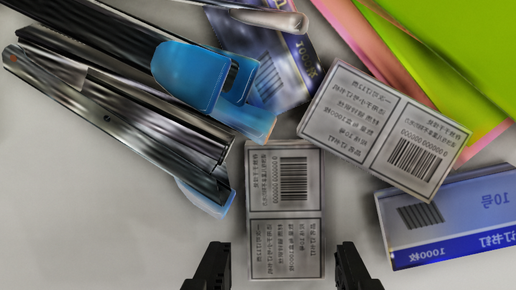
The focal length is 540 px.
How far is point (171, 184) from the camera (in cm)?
20.4
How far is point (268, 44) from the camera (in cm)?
18.4
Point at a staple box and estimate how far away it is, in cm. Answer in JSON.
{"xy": [279, 216], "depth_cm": 19.4}
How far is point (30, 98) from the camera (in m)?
0.20
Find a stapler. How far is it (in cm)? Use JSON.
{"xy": [224, 75], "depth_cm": 15.1}
